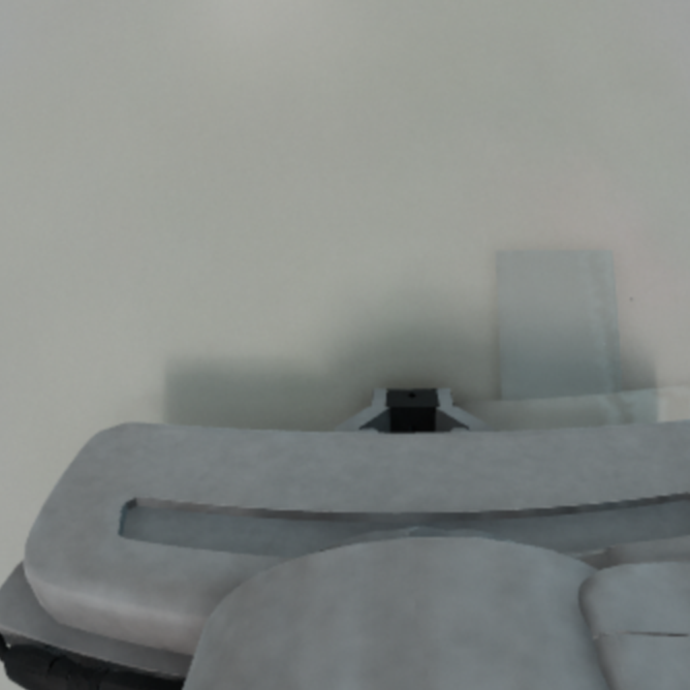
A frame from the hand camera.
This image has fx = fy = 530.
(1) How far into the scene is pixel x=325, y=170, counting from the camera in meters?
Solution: 0.215 metres
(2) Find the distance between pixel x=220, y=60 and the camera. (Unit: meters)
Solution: 0.224 metres
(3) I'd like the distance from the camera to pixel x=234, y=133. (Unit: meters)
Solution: 0.221 metres
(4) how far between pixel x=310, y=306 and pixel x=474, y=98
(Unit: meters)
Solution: 0.116 metres
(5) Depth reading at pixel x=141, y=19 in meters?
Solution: 0.231 metres
